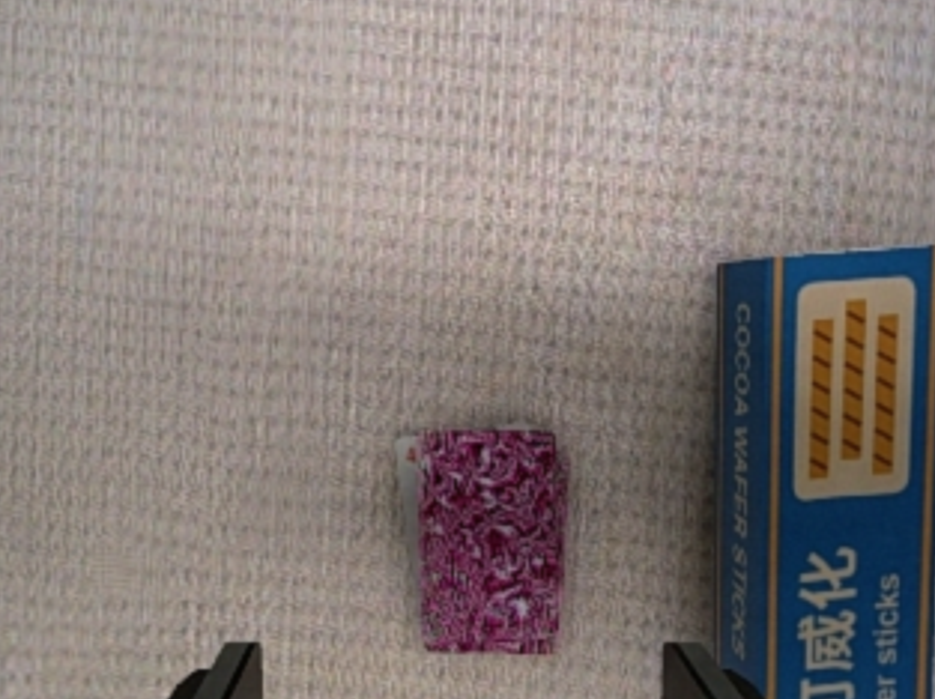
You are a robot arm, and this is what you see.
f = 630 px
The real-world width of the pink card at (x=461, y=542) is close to 2.2 in.
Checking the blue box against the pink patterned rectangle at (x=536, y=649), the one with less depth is the blue box.
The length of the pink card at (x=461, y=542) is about 3.4 in.
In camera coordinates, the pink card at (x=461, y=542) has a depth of 10.2 in.
